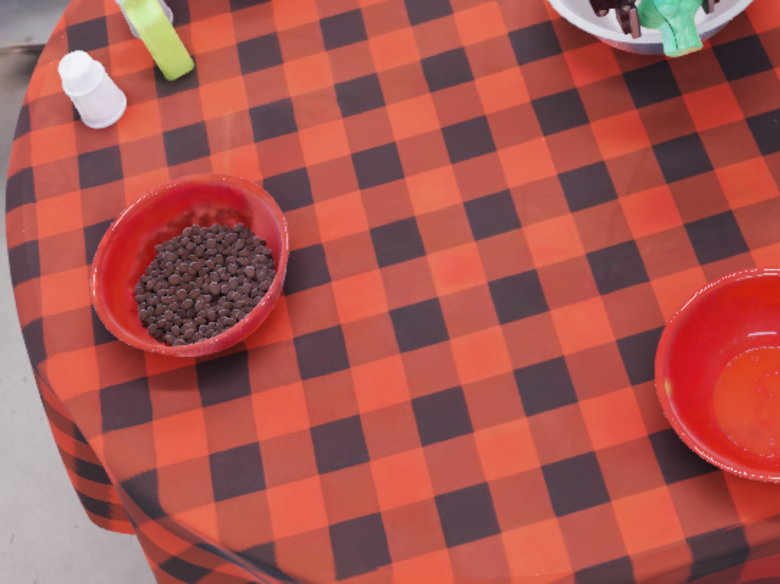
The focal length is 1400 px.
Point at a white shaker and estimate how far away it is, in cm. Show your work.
Pixel: (81, 82)
Edge pixels: (71, 101), (109, 76)
Size in pixels = √((109 - 71)² + (101 - 76)²) = 45 px
Actual size ≈ 3.9 cm
Distance = focal length × actual size / size in pixels = 1400 × 3.9 / 45 = 121.3 cm
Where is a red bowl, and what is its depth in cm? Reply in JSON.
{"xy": [777, 390], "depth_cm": 100.3}
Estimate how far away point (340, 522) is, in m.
1.01
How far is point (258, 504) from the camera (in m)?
1.03
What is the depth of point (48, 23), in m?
2.41
